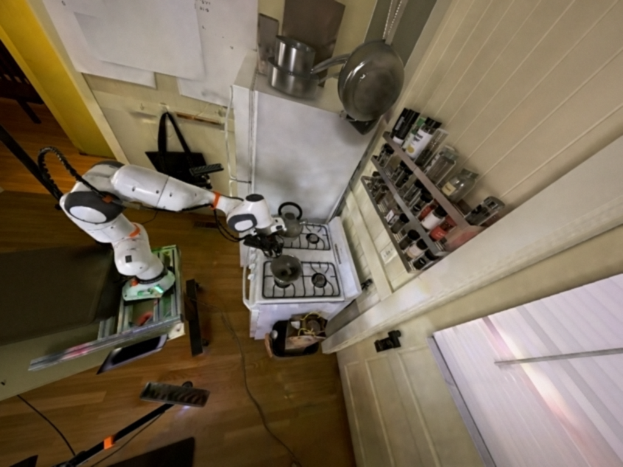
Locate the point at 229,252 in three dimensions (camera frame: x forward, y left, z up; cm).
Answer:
(211.9, 94.0, -21.3)

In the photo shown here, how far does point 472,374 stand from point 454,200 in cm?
59.6

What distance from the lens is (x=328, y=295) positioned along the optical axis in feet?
3.562

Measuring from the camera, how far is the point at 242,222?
2.362 ft

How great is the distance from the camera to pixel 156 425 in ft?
3.955

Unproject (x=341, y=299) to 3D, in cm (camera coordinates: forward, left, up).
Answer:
(109.7, -17.5, -39.2)

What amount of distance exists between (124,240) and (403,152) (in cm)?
120.0

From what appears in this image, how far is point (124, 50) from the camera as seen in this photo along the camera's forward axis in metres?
1.204

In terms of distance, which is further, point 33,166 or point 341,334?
point 341,334

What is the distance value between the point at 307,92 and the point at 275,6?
805 mm

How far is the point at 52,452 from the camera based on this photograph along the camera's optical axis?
1.055 meters

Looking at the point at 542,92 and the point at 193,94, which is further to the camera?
the point at 193,94

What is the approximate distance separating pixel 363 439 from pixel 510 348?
51.97 inches

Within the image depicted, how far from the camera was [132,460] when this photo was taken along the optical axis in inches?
43.10

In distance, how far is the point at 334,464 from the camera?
1.287 m

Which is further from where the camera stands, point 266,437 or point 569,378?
point 266,437

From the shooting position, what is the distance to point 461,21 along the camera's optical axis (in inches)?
25.64
